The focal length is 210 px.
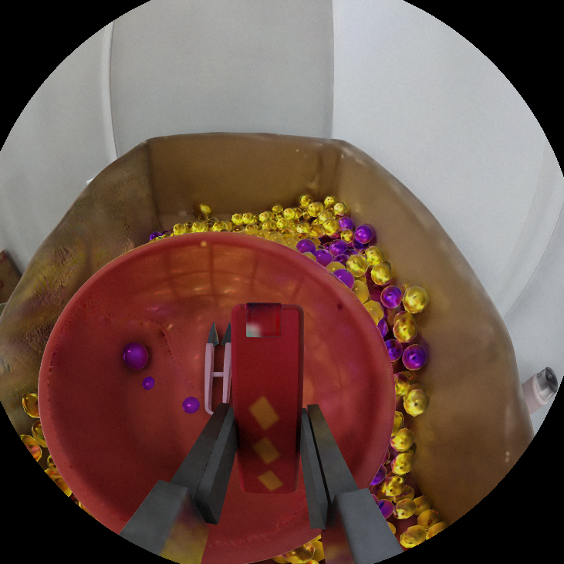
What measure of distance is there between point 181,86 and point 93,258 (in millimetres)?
412

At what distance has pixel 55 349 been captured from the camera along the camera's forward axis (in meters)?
0.086

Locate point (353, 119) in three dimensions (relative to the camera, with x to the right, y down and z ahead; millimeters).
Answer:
(152, -337, 325)

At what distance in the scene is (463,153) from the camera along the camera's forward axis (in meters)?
0.138

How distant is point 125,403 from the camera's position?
137 millimetres

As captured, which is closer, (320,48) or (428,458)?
(428,458)

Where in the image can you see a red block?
(254,372)

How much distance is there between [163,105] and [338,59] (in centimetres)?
42.6

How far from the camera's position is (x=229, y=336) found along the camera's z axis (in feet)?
0.702

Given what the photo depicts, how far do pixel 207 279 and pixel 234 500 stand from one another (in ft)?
0.719

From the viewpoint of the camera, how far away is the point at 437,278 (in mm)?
195

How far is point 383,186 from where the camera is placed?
282 millimetres

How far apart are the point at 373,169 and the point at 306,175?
0.525ft

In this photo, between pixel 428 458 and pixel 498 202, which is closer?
pixel 498 202

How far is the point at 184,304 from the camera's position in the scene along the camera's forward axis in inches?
9.26

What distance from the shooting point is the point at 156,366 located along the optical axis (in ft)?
0.598

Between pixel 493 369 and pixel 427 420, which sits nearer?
pixel 493 369

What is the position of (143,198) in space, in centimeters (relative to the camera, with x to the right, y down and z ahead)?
(-27.7, -16.6, 33.3)
